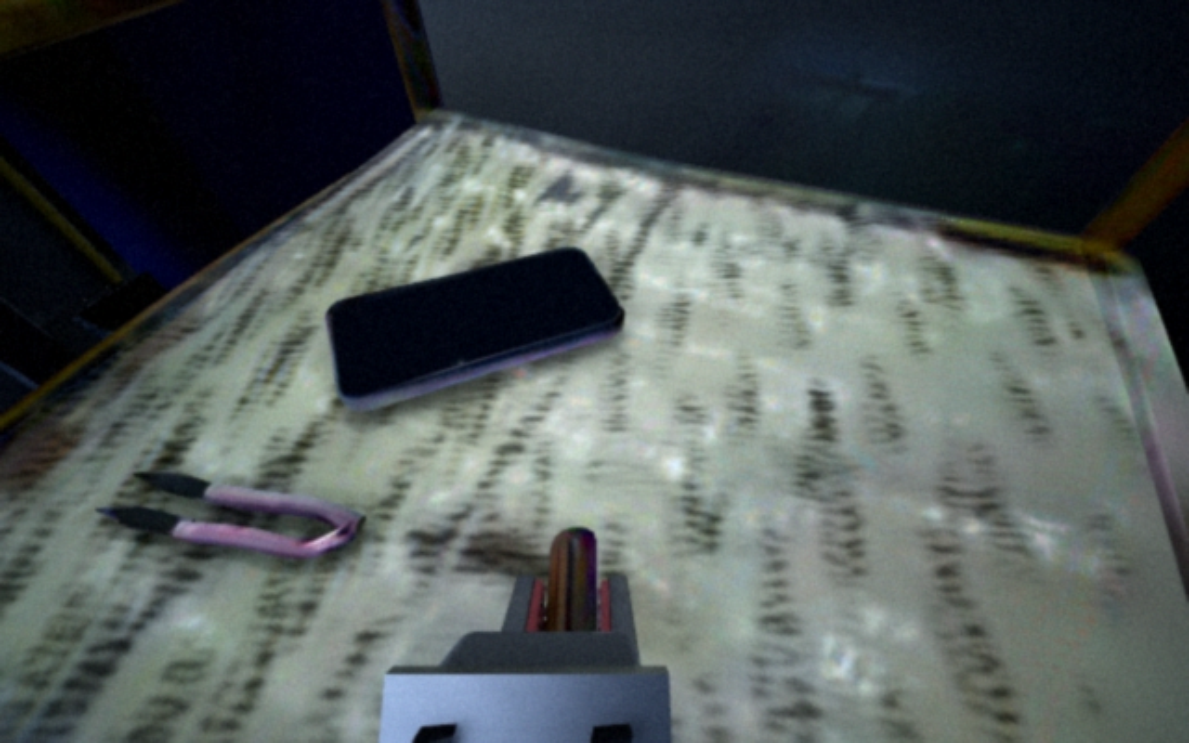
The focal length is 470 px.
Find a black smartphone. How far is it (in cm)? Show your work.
Location: (495, 325)
Edge pixels: (332, 360), (610, 291)
Size in the image = sqrt((610 - 332)^2 + (360 - 291)^2) = 286 px
True size: about 14.0 cm
Distance = focal length * true size / size in the image = 470 * 14.0 / 286 = 23.0 cm
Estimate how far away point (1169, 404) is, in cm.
22.1
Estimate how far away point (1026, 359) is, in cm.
23.7
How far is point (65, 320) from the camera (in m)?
1.009
